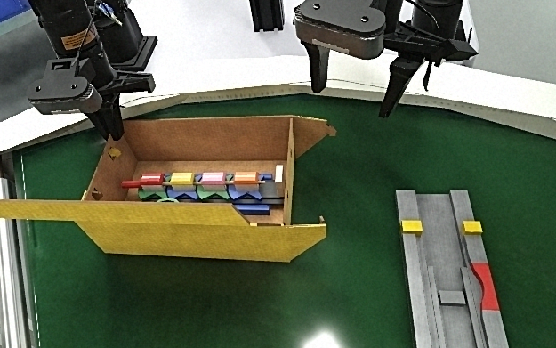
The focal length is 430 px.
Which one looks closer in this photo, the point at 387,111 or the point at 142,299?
the point at 387,111

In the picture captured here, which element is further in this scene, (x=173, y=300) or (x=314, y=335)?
(x=173, y=300)

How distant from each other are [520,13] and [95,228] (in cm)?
217.0

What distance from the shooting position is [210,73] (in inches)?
28.98

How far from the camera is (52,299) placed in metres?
0.545

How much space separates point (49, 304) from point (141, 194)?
0.191 m

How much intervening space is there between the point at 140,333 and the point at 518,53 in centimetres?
193.9

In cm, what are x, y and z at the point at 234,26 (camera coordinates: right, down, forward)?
(-9.7, -31.9, 91.8)

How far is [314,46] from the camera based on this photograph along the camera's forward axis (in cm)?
47.0

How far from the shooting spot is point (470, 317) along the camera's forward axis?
0.480m

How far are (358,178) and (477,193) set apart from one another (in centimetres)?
14.6

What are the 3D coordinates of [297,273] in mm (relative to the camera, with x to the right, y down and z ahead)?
(22, 123, 539)

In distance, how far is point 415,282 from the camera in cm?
49.5

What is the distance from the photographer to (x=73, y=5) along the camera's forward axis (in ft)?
1.501

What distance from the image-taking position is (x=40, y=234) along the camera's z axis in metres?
0.611

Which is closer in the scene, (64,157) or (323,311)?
(323,311)

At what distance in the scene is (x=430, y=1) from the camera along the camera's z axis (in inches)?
28.01

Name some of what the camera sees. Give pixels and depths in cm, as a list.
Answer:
- cardboard box (251, 142): 61.8 cm
- long grey track (431, 229): 55.3 cm
